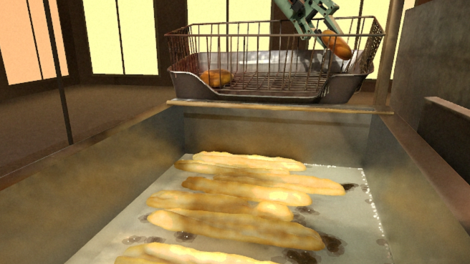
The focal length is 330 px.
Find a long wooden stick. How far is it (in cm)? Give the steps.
Position in the image: (302, 109)
Edge pixels: (166, 102), (393, 113)
Size in the image = √((393 - 166)² + (113 - 102)²) = 227 px
Real size ≈ 48.8 cm
Distance = focal length × real size / size in the image = 330 × 48.8 / 227 = 70.9 cm
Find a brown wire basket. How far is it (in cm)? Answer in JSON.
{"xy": [367, 62], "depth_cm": 76.5}
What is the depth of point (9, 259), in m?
0.382
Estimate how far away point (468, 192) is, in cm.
34.3
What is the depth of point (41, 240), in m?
0.426
